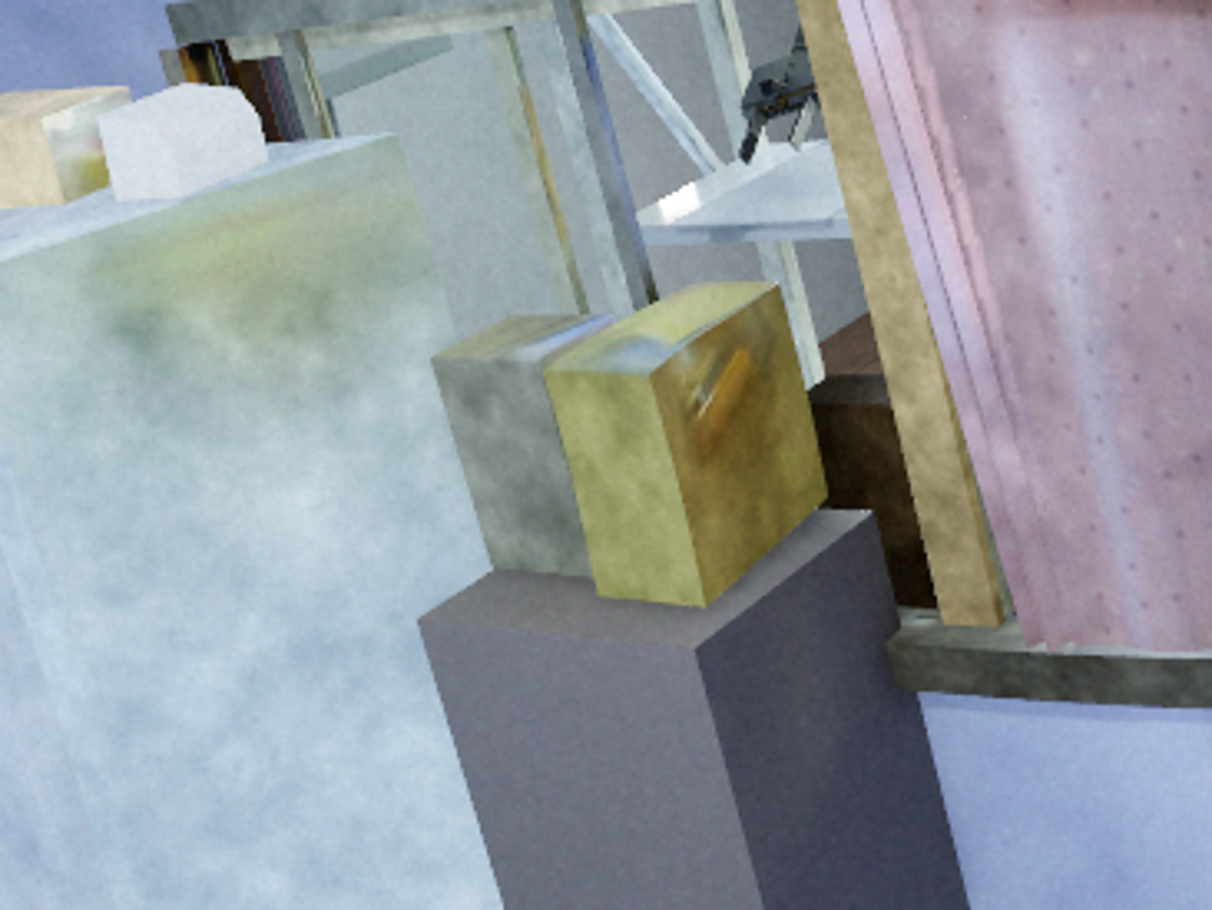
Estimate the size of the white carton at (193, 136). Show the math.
Physical span ≈ 20.6 cm
Opposite edges: (107, 165), (257, 115)
Apparent span = sqrt((257 - 107)^2 + (165 - 115)^2) = 158 px
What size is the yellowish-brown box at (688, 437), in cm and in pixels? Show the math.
Physical span ≈ 39.8 cm
Opposite edges: (655, 301), (726, 588)
Apparent span = sqrt((726 - 655)^2 + (588 - 301)^2) = 296 px
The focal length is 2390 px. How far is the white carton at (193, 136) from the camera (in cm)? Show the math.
Depth = focal length * physical span / apparent span = 2390 * 20.6 / 158 = 311.6 cm
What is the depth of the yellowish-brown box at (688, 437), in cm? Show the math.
Depth = focal length * physical span / apparent span = 2390 * 39.8 / 296 = 321.4 cm
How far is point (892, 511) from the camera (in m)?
3.314
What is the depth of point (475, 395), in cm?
318.3
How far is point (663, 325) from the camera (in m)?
3.061
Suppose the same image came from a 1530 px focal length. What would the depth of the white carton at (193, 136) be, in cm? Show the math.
Depth = focal length * physical span / apparent span = 1530 * 20.6 / 158 = 199.5 cm
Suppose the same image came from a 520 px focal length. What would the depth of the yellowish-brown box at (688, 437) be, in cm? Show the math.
Depth = focal length * physical span / apparent span = 520 * 39.8 / 296 = 69.9 cm
